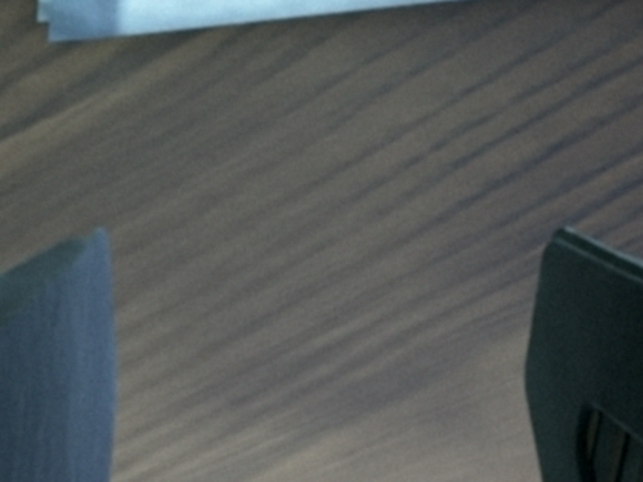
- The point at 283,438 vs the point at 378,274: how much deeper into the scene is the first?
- by 1.7 inches
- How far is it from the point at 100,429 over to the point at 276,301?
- Looks like 5.5 inches.
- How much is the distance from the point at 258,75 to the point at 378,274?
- About 2.3 inches apart.
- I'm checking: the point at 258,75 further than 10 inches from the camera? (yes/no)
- No.
